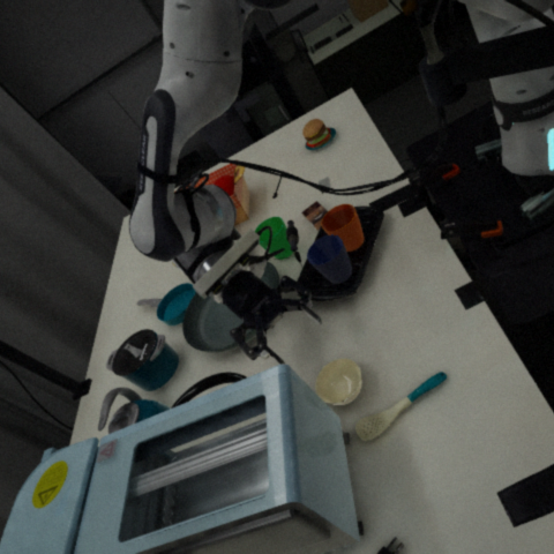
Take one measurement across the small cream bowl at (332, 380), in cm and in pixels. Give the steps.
True span ≈ 7.5 cm
Edge pixels: (338, 359), (338, 405)
Span in the image = 405 − 359 = 46 px
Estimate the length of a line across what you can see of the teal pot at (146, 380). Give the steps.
True span ≈ 10.6 cm
Edge pixels: (139, 387), (169, 344)
Span in the image = √((169 − 139)² + (387 − 344)²) = 52 px
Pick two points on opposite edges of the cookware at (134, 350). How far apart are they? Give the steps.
True span ≈ 11.3 cm
Edge pixels: (113, 372), (153, 332)
Span in the image = √((153 − 113)² + (372 − 332)²) = 57 px
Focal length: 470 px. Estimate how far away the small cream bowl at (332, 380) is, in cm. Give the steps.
Distance = focal length × true span / span in the image = 470 × 7.5 / 46 = 76.6 cm
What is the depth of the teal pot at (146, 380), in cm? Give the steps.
Distance = focal length × true span / span in the image = 470 × 10.6 / 52 = 95.8 cm
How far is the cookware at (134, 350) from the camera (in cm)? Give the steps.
Distance = focal length × true span / span in the image = 470 × 11.3 / 57 = 93.2 cm
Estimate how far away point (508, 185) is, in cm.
91.0
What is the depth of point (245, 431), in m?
0.692
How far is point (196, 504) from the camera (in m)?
0.659
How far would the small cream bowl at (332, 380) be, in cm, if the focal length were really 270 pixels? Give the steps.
Distance = focal length × true span / span in the image = 270 × 7.5 / 46 = 44.0 cm
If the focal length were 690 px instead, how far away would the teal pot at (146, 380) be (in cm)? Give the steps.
Distance = focal length × true span / span in the image = 690 × 10.6 / 52 = 140.7 cm
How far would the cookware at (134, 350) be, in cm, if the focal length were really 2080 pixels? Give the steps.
Distance = focal length × true span / span in the image = 2080 × 11.3 / 57 = 412.4 cm
